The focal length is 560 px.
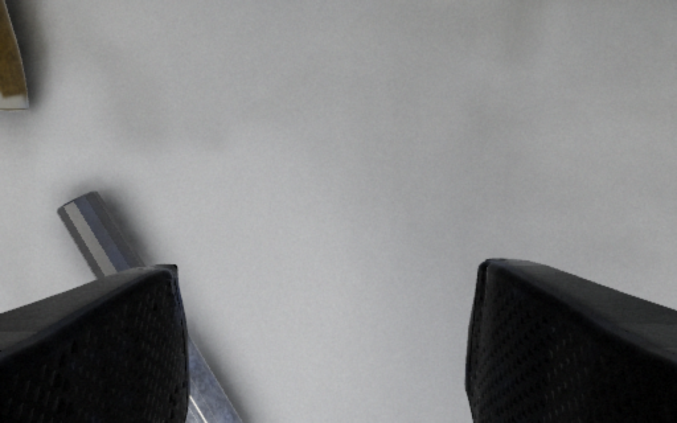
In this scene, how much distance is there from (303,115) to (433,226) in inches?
2.09

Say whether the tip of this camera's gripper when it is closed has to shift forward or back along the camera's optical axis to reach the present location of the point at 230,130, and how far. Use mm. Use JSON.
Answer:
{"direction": "forward", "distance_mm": 84}

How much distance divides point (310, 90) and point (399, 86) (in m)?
0.027

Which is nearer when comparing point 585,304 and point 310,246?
point 585,304

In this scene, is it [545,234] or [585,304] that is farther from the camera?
[545,234]

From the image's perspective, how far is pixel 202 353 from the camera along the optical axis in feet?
0.580

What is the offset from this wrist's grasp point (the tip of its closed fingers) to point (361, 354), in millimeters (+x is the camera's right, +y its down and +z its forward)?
(9, 30, 97)

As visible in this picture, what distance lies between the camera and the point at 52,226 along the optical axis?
0.551 feet

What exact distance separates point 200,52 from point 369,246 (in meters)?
0.077

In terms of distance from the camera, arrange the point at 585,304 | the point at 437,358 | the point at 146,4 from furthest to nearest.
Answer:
the point at 437,358 → the point at 146,4 → the point at 585,304

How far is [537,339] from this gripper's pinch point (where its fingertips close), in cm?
3.5

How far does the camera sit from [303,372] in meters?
0.180

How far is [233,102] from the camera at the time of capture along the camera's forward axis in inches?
6.58

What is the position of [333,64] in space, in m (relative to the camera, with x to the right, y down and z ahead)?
(-0.001, -0.044, 0.168)

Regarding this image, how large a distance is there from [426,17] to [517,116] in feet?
0.136

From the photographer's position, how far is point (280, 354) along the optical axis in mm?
179

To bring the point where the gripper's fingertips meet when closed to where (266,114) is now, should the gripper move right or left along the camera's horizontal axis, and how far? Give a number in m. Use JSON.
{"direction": "left", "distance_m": 0.020}

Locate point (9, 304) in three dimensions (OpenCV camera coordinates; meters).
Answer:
(-0.100, 0.028, 0.170)

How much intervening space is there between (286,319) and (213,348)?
25mm

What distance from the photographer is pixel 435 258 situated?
178 millimetres

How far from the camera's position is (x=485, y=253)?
0.587 feet

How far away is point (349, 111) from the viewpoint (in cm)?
17.0

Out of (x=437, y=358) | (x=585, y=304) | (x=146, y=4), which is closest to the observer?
(x=585, y=304)

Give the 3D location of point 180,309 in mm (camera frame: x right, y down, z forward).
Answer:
(-22, 14, 79)

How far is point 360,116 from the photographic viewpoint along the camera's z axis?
0.170m
